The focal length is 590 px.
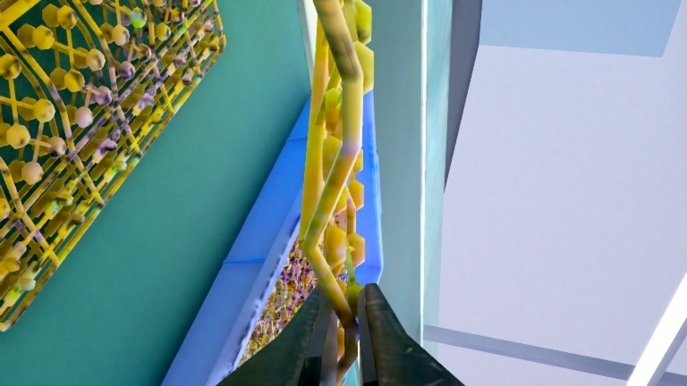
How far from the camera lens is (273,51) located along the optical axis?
0.49 meters

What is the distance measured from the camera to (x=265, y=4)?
1.505ft

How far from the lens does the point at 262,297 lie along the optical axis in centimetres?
39.9

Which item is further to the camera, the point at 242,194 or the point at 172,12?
the point at 242,194

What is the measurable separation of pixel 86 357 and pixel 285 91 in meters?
0.29

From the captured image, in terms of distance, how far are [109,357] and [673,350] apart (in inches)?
49.02

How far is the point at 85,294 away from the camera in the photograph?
300mm

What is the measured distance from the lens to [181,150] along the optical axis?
370mm

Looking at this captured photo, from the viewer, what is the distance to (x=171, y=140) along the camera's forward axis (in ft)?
1.17

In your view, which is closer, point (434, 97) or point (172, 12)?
point (172, 12)

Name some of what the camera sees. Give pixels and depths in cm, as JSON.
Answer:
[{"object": "plastic runner", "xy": [340, 155], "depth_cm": 9.5}]

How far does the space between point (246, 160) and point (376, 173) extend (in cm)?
22.4

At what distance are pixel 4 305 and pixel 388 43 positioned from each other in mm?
738

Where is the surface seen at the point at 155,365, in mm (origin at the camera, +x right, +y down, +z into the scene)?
(-121, 111, 375)

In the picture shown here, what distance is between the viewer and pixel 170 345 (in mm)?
390

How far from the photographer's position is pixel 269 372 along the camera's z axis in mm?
92

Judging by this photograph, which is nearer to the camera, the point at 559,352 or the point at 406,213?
the point at 406,213

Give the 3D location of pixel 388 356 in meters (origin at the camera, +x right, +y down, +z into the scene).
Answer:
(0.007, 0.027, 0.096)
